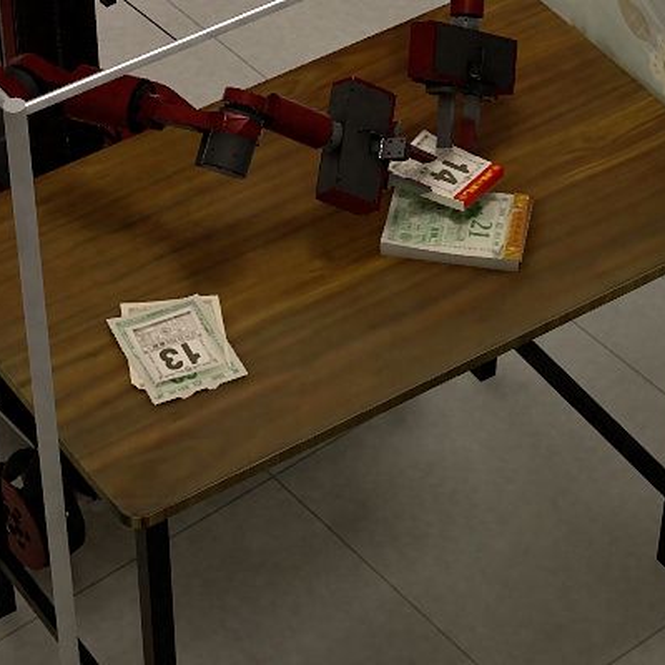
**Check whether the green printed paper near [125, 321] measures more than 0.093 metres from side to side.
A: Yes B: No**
A

